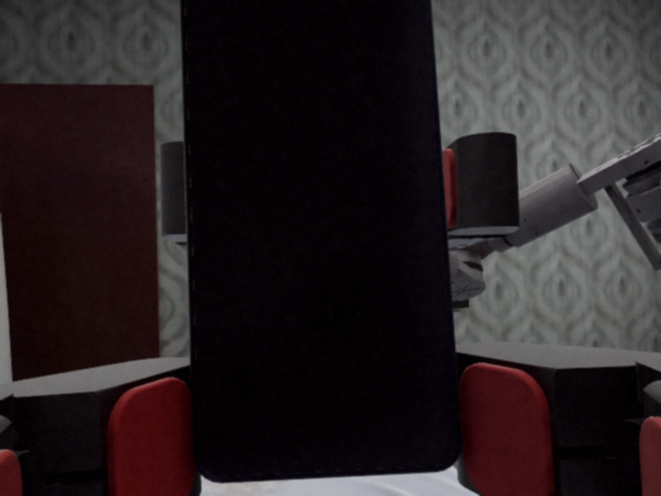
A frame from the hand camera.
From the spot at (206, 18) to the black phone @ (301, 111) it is 3.9 centimetres.
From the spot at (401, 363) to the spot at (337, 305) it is 2.3 centimetres.
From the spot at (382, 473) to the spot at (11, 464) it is 9.1 centimetres.
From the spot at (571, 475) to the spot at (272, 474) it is 7.4 centimetres.
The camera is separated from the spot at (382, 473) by 14.6 centimetres.
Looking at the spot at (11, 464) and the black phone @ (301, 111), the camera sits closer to the spot at (11, 464).
